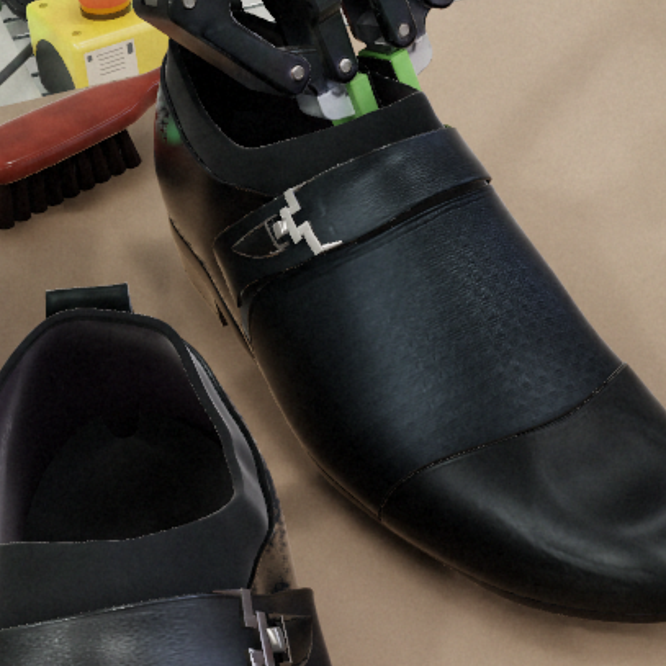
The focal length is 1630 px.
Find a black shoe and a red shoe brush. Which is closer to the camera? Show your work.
Black shoe: at (452, 362), depth ≈ 48.7 cm
Red shoe brush: at (85, 121), depth ≈ 66.9 cm
Comparison: 48.7 < 66.9
Closer to the camera: black shoe
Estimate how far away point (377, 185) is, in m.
0.503
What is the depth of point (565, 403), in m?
0.478
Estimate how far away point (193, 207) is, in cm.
55.9
